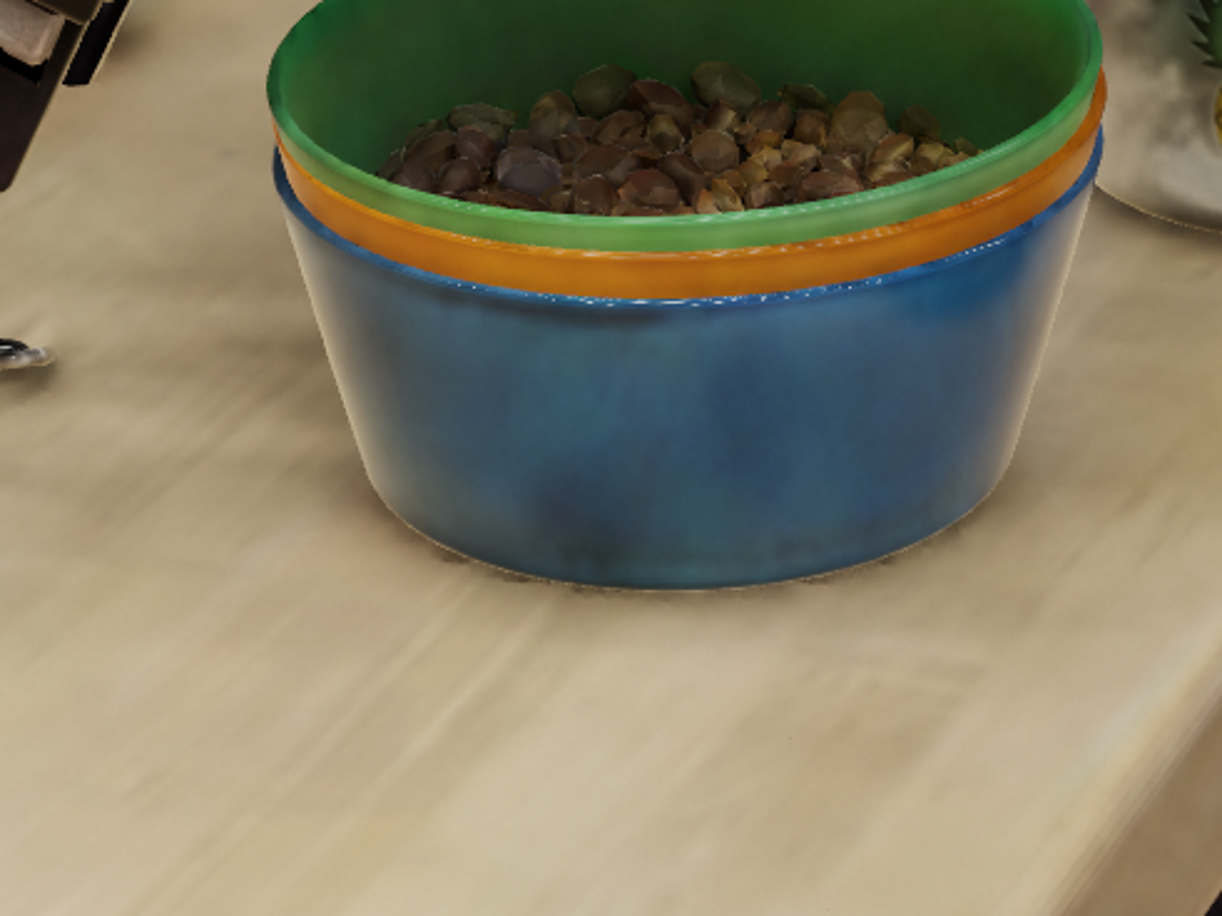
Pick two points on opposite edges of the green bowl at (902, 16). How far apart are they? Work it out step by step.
Physical size ≈ 11.9 cm
Edge pixels: (266, 75), (1096, 75)
Size in the image = 1096 - 266 = 830 px
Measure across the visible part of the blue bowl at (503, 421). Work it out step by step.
Physical size ≈ 10.0 cm
Edge pixels: (333, 372), (1044, 353)
Size in the image = √((1044 - 333)² + (372 - 353)²) = 711 px
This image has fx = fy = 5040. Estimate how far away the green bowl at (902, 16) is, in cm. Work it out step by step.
Distance = focal length × physical size / size in the image = 5040 × 11.9 / 830 = 72.3 cm
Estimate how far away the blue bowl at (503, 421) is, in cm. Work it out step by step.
Distance = focal length × physical size / size in the image = 5040 × 10.0 / 711 = 70.9 cm
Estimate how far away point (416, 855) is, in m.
0.64
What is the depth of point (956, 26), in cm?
75.4
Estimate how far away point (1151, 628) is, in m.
0.69
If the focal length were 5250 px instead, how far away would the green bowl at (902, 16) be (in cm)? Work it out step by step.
Distance = focal length × physical size / size in the image = 5250 × 11.9 / 830 = 75.3 cm
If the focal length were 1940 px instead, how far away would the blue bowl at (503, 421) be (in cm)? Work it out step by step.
Distance = focal length × physical size / size in the image = 1940 × 10.0 / 711 = 27.3 cm
